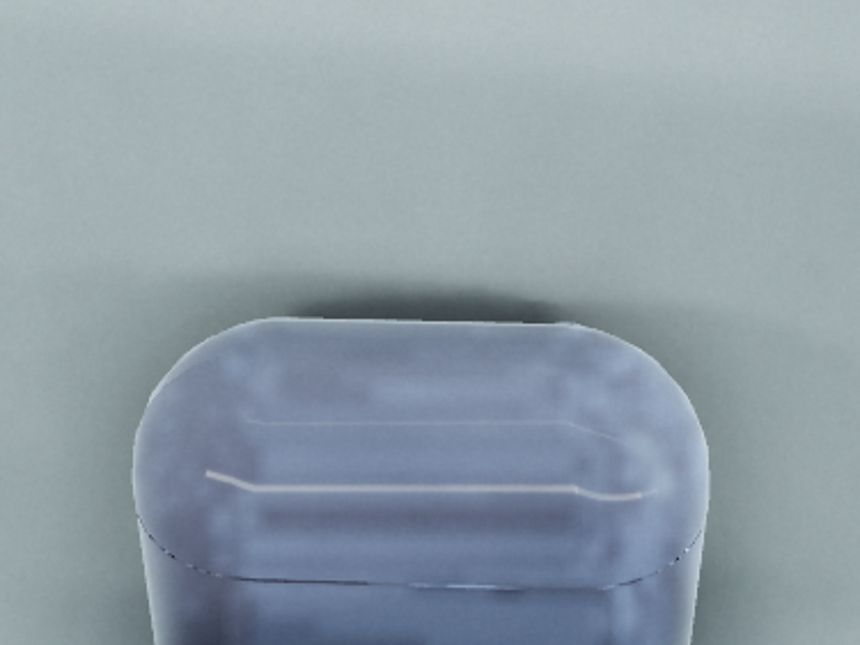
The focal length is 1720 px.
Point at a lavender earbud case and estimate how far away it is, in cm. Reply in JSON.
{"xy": [450, 609], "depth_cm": 13.0}
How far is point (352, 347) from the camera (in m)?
0.129
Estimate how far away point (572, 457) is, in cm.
12.4
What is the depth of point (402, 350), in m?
0.129
